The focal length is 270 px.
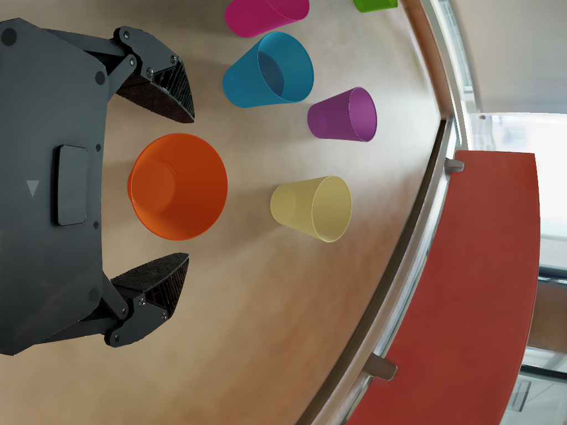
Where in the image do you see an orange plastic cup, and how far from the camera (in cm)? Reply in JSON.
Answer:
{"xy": [169, 196], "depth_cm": 25.6}

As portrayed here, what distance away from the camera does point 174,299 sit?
147 millimetres

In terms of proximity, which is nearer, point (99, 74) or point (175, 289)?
point (99, 74)

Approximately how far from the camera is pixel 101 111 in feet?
0.21

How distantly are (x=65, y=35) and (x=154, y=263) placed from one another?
5.35 inches

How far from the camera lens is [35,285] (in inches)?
1.72

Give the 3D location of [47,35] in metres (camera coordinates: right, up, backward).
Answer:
(-0.059, 0.044, -0.037)

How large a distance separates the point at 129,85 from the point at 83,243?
8.6 centimetres

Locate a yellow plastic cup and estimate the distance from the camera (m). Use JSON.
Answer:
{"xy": [314, 207], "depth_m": 0.368}

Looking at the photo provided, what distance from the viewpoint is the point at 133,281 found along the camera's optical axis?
12.2 cm

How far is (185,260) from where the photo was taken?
0.553 feet

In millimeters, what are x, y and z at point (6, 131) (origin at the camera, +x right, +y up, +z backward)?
(-61, 18, -34)

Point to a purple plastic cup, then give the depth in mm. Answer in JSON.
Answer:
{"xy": [360, 118], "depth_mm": 381}

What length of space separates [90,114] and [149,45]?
0.06 metres

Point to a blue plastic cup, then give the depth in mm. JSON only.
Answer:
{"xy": [251, 83], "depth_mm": 235}

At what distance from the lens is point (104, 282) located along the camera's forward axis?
0.283 feet

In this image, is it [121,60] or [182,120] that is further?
[182,120]

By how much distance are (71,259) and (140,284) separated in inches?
2.68

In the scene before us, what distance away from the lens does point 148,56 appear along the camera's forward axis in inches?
3.89

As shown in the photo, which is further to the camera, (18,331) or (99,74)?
(99,74)

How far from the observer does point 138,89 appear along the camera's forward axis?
0.363 ft
